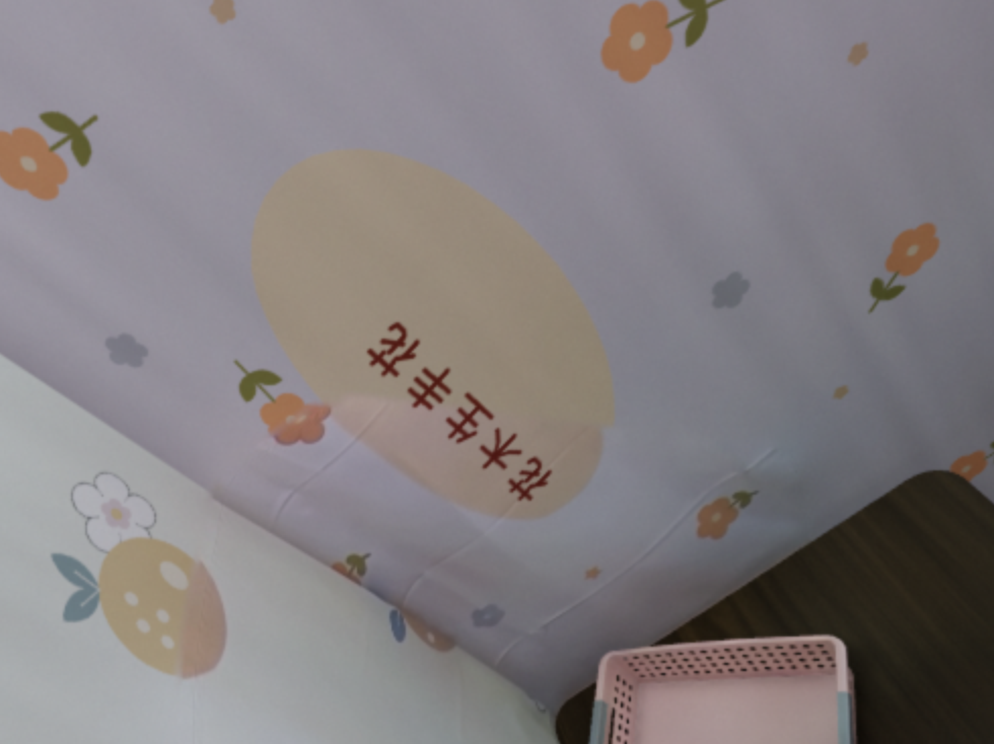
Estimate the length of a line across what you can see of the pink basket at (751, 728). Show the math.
True span: about 29.8 cm
Edges: (588, 741), (856, 741)
Apparent span = 856 - 588 = 268 px
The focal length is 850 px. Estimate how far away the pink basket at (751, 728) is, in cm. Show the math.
Distance = focal length * true span / apparent span = 850 * 29.8 / 268 = 94.5 cm
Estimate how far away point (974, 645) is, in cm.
90.7
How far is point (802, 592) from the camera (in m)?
1.061
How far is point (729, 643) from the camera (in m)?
0.996
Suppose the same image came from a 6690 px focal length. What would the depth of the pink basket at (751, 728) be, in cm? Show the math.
Distance = focal length * true span / apparent span = 6690 * 29.8 / 268 = 743.9 cm
